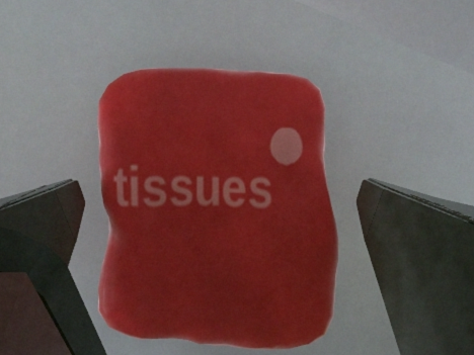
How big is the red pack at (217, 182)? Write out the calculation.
Actual size ~ 8.0 cm
Opposite edges: (217, 68), (218, 345)
Size in the image = sqrt((218 - 217)**2 + (345 - 68)**2) = 277 px
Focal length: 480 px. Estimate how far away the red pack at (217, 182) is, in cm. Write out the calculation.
Depth = focal length * actual size / size in the image = 480 * 8.0 / 277 = 13.9 cm
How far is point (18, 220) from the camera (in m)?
0.11
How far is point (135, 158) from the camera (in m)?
0.14
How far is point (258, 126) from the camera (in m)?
0.14
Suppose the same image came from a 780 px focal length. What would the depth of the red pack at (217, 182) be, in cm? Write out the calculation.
Depth = focal length * actual size / size in the image = 780 * 8.0 / 277 = 22.5 cm
